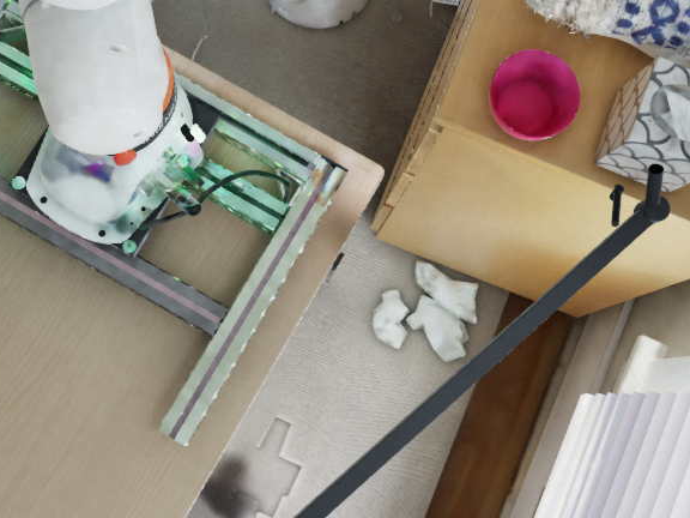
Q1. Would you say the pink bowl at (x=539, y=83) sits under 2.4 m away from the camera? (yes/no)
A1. Yes.

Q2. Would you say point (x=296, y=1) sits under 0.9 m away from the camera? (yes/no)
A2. No.

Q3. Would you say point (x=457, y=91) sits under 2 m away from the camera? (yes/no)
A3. Yes.

